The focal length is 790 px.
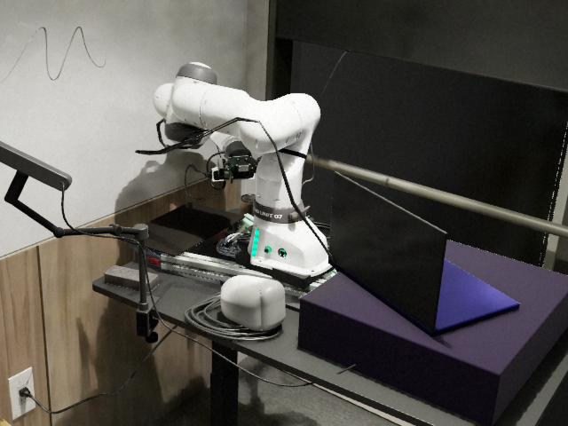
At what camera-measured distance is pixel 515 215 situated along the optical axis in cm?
252.8

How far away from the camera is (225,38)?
265.6cm

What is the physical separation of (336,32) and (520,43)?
0.644m

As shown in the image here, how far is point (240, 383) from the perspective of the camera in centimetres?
317.3

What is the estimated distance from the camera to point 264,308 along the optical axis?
66.77 inches

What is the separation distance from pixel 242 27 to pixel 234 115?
983 mm

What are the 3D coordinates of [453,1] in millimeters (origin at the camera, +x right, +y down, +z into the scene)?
(520, -651, 2450)

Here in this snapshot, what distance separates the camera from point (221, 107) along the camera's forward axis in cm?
185.4

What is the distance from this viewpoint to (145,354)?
277.3 cm

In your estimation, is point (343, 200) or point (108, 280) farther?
point (108, 280)

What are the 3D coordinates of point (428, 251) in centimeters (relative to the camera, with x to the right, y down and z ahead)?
(27.2, 7.3, 150.1)

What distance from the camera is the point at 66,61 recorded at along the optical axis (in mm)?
2138

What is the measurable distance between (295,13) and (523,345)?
164.7 centimetres

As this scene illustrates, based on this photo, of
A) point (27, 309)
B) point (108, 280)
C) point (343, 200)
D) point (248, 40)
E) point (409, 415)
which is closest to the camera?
point (409, 415)

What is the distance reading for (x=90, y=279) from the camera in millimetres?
2445

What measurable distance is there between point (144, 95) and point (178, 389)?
1.182 meters

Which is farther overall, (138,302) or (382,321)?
(138,302)
